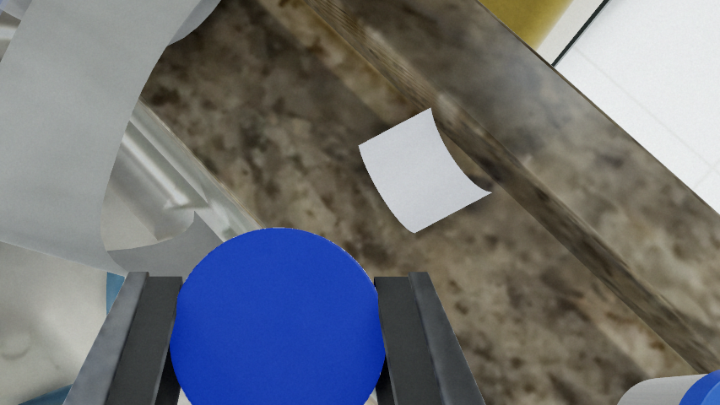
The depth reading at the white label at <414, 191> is twenty-six centimetres.
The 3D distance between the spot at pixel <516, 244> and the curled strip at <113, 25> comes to seventeen centimetres.
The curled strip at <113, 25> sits twenty-three centimetres from the camera.
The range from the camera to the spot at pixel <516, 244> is twenty-six centimetres.
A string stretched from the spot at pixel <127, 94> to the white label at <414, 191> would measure eleven centimetres.
